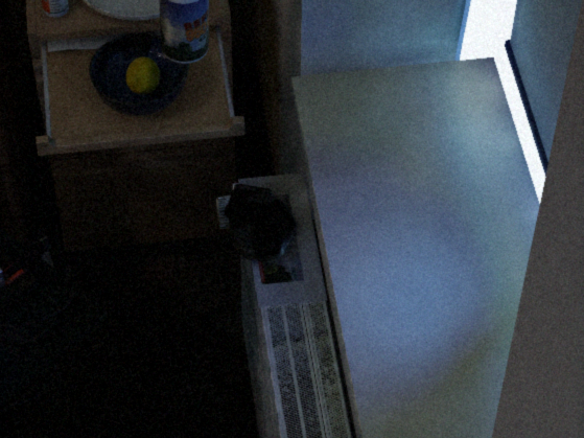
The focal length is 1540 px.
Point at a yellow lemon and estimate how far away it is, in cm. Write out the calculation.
Position in the image: (145, 75)
Endpoints: (143, 56), (143, 95)
Size in the image = 95 − 56 = 39 px
Physical size ≈ 7.4 cm
Distance from the camera = focal length × physical size / size in the image = 1540 × 7.4 / 39 = 292.2 cm
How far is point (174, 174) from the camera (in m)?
3.309
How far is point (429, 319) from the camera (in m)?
2.484
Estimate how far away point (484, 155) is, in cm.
270.3
